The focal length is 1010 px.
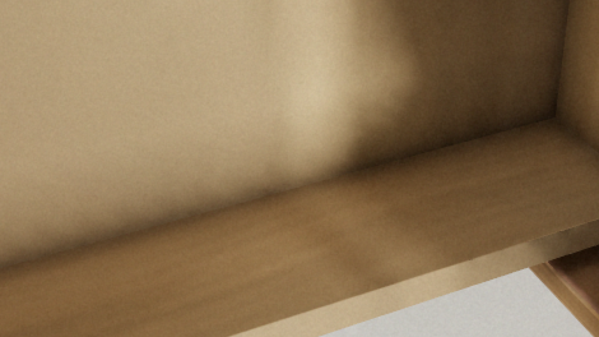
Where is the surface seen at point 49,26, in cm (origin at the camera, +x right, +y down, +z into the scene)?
(-7.7, -4.4, 31.8)

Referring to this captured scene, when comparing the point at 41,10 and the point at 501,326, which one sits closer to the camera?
the point at 41,10

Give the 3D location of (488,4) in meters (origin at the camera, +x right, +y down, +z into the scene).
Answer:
(0.072, -0.062, 0.379)

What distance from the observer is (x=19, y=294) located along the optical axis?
0.345 meters

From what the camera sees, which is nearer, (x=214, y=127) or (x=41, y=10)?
(x=41, y=10)

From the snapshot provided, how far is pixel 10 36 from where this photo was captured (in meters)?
0.315

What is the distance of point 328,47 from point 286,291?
0.290ft

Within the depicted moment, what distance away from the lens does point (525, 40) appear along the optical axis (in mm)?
396

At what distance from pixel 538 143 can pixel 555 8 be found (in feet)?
0.181

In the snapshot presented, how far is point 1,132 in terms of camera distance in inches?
13.01

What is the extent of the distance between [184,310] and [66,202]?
58 millimetres

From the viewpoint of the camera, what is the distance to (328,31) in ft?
1.174

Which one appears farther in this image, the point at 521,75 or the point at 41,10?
the point at 521,75

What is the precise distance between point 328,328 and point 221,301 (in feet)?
0.121

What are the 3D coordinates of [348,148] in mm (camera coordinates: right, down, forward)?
(19, -8, 389)

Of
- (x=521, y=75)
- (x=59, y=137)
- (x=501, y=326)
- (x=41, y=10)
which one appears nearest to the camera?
(x=41, y=10)

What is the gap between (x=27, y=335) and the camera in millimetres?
328

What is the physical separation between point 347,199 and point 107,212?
8.8 cm

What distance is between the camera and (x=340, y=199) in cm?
38.2

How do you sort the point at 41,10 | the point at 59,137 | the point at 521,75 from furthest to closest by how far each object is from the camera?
the point at 521,75 > the point at 59,137 > the point at 41,10

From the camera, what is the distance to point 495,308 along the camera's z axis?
0.580 m

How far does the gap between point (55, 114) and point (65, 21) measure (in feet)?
0.107

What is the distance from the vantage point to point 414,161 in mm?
401
